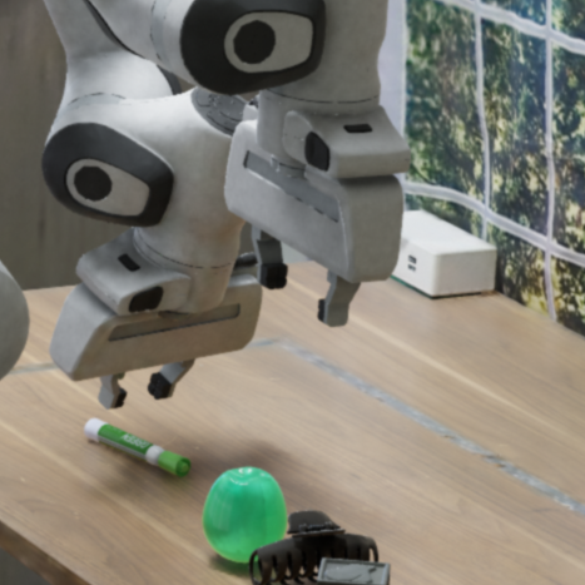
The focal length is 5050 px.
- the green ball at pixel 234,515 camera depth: 4.03 m.
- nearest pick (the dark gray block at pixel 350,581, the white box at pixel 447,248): The dark gray block.
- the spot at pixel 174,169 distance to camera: 4.14 m.
